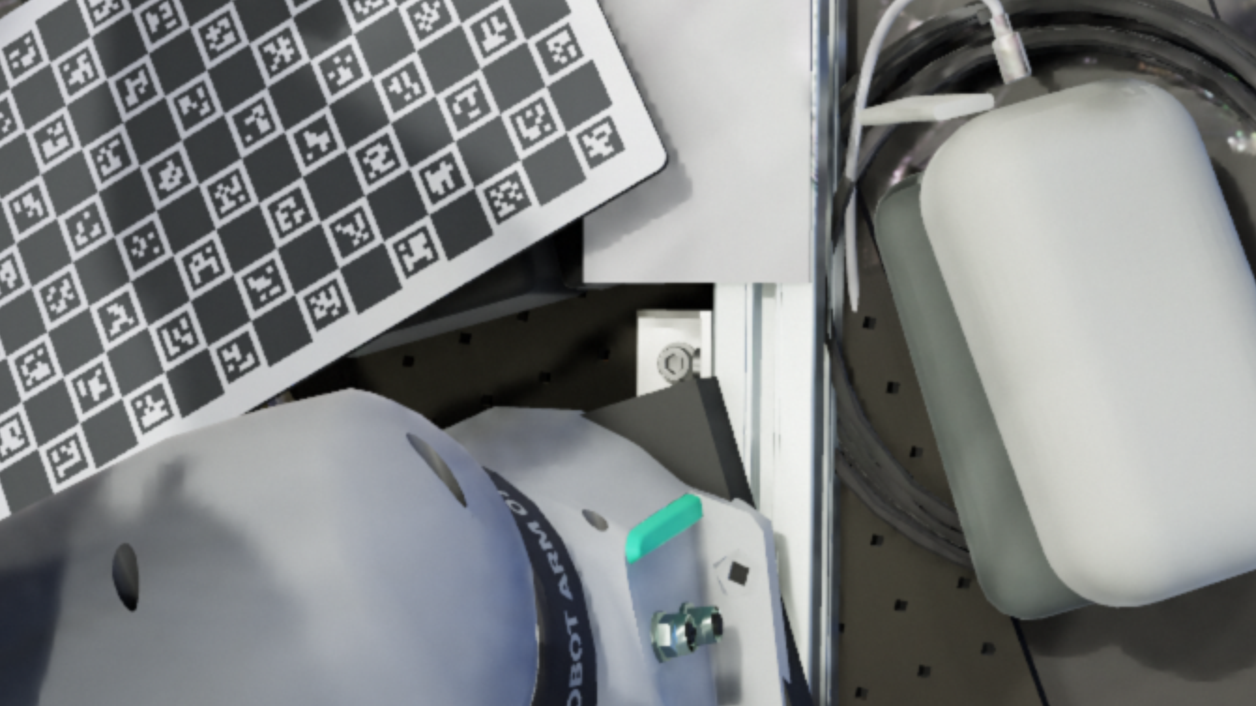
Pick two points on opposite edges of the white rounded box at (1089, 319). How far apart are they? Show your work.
Real size ≈ 17.1 cm
Opposite edges: (1024, 101), (1173, 596)
Size in the image = sqrt((1173 - 1024)^2 + (596 - 101)^2) = 517 px
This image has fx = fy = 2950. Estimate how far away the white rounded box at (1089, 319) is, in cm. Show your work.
Depth = focal length * real size / size in the image = 2950 * 17.1 / 517 = 97.6 cm
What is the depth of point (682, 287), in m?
1.111
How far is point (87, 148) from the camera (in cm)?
113.2
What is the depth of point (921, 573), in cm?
108.3
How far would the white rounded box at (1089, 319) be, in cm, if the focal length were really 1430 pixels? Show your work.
Depth = focal length * real size / size in the image = 1430 * 17.1 / 517 = 47.3 cm
